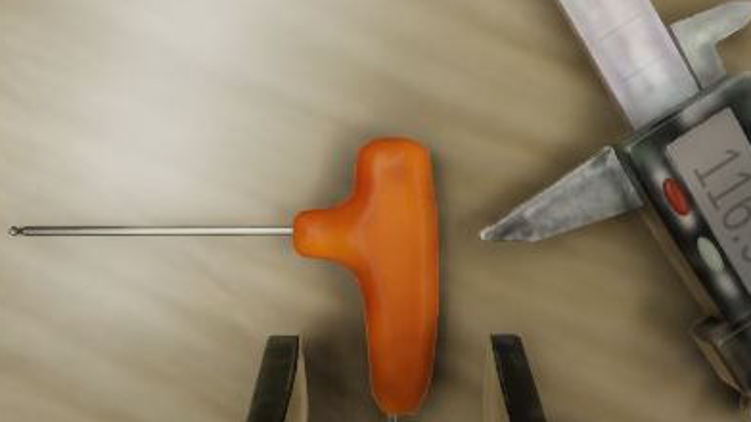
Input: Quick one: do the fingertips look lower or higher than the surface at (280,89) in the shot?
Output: lower
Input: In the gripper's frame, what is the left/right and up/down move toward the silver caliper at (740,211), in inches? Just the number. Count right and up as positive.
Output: (2.8, 1.3)
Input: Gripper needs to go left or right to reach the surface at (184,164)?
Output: left
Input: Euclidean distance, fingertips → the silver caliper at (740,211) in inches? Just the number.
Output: 3.1
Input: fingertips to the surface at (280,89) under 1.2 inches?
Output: no
